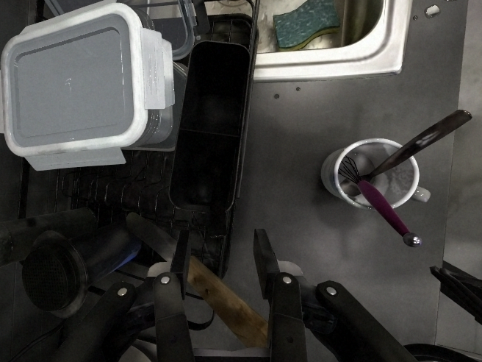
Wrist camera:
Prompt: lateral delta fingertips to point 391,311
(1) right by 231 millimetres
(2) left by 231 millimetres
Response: (1)

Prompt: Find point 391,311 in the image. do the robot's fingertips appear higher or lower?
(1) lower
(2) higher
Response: (2)

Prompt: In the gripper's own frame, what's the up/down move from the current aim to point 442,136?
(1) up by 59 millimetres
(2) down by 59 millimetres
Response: (1)

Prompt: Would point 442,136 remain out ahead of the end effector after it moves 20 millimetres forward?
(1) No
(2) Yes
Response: (2)

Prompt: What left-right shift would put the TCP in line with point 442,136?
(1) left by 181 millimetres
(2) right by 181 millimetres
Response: (2)

